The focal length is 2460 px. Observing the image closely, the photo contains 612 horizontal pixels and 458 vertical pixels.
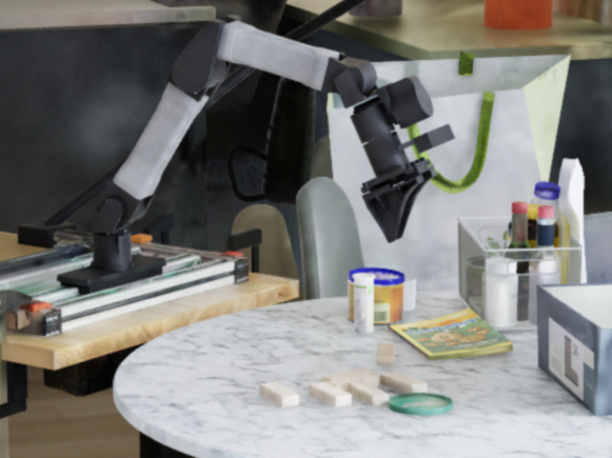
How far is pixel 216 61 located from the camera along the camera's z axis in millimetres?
3867

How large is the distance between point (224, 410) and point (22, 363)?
22.61 inches

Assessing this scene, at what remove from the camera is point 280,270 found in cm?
497.8

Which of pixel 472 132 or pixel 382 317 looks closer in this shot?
pixel 382 317

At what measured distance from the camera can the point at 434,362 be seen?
3.493 metres

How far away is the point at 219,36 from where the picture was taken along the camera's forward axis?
3.816 m

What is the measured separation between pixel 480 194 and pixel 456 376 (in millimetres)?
1567

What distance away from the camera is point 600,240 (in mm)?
4285

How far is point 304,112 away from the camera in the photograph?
16.733ft

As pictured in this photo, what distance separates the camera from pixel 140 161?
391.8 centimetres

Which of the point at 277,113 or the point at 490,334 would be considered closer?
the point at 490,334

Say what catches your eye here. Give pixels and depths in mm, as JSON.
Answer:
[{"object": "bottle", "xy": [516, 232], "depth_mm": 3699}, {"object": "yellow book", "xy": [428, 336], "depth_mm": 3610}]

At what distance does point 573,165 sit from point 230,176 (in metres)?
1.490

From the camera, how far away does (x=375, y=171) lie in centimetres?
379.1

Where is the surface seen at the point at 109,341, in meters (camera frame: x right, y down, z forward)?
(-0.303, 0.173, 3.780)

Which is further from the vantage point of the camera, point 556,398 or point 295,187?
point 295,187

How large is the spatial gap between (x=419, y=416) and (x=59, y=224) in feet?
4.571

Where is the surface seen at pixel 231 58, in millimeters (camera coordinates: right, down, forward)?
(-116, -265, 3829)
